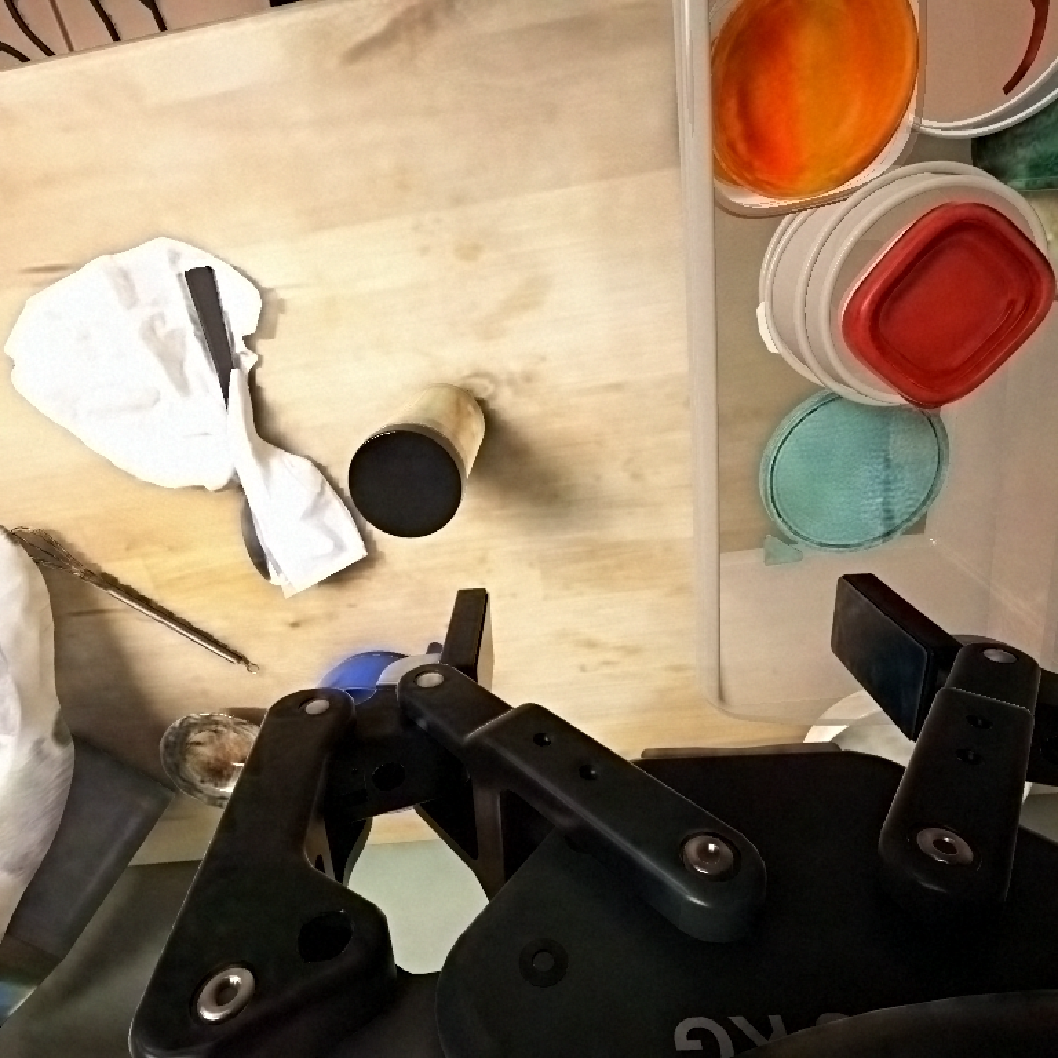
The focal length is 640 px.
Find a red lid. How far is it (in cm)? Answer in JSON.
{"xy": [987, 294], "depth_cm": 24.9}
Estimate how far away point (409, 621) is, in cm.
42.7
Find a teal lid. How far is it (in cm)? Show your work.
Position in the image: (839, 459)
Edges: (761, 457), (939, 492)
Size in pixels = √((939 - 761)² + (492 - 457)²) = 181 px
True size ≈ 10.4 cm
Distance from the camera = focal length · true size / size in pixels = 640 · 10.4 / 181 = 36.8 cm
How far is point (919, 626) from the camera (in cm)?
12.7
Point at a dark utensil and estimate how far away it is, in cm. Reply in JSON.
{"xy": [210, 302], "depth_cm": 34.1}
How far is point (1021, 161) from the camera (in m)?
0.277
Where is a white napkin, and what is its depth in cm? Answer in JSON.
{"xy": [120, 382], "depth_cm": 35.3}
